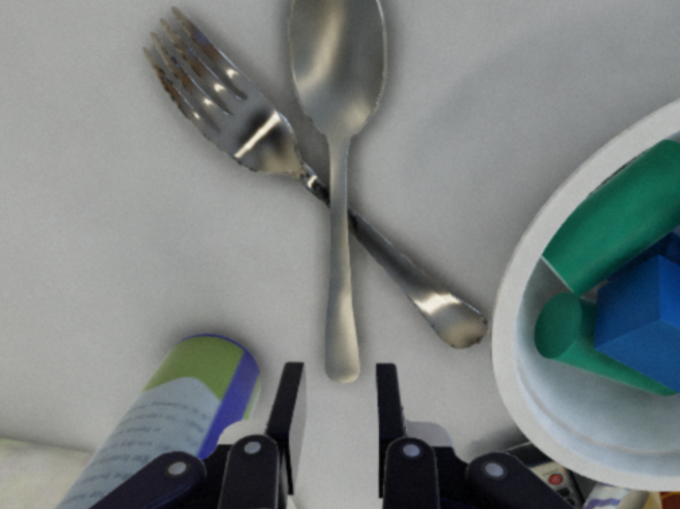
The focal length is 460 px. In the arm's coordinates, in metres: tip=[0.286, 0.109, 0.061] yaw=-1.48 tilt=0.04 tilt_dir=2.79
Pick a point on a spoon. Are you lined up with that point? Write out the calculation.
Spoon: at (342, 85)
Going straight down, the gripper lands at: (348, 307)
Error right in the picture ≈ -0.002 m
Error up in the picture ≈ 0.093 m
Picture right, in the arm's axes = (cos(yaw), sin(yaw)) = (cos(-1.48), sin(-1.48)) = (0.091, -0.996)
Picture up, in the arm's axes = (-sin(yaw), cos(yaw)) = (0.996, 0.091)
Move = error right * picture right + error up * picture up = -0.002 * (0.091, -0.996) + 0.093 * (0.996, 0.091) = (0.092, 0.010) m
New position = tip + move = (0.286, 0.109) + (0.092, 0.010) = (0.378, 0.119) m
Length of the move = sqrt(0.092^2 + 0.010^2) = 0.093 m
Lined up (within 0.02 m)? 0.093 >= 0.02, so no
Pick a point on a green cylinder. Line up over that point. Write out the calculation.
Green cylinder: at (653, 195)
Going straight down, the gripper lands at: (348, 307)
Error right in the picture ≈ 0.110 m
Error up in the picture ≈ 0.057 m
Picture right, in the arm's axes = (cos(yaw), sin(yaw)) = (cos(-1.48), sin(-1.48)) = (0.091, -0.996)
Picture up, in the arm's axes = (-sin(yaw), cos(yaw)) = (0.996, 0.091)
Move = error right * picture right + error up * picture up = 0.110 * (0.091, -0.996) + 0.057 * (0.996, 0.091) = (0.067, -0.104) m
New position = tip + move = (0.286, 0.109) + (0.067, -0.104) = (0.353, 0.005) m
Length of the move = sqrt(0.067^2 + (-0.104)^2) = 0.124 m
Lined up already (within 0.02 m)? 0.124 >= 0.02, so no
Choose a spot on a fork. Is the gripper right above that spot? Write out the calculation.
Fork: at (265, 152)
Going straight down, the gripper lands at: (348, 307)
Error right in the picture ≈ -0.031 m
Error up in the picture ≈ 0.070 m
Picture right, in the arm's axes = (cos(yaw), sin(yaw)) = (cos(-1.48), sin(-1.48)) = (0.091, -0.996)
Picture up, in the arm's axes = (-sin(yaw), cos(yaw)) = (0.996, 0.091)
Move = error right * picture right + error up * picture up = -0.031 * (0.091, -0.996) + 0.070 * (0.996, 0.091) = (0.067, 0.037) m
New position = tip + move = (0.286, 0.109) + (0.067, 0.037) = (0.353, 0.146) m
Length of the move = sqrt(0.067^2 + 0.037^2) = 0.077 m
Lined up (within 0.02 m)? 0.077 >= 0.02, so no
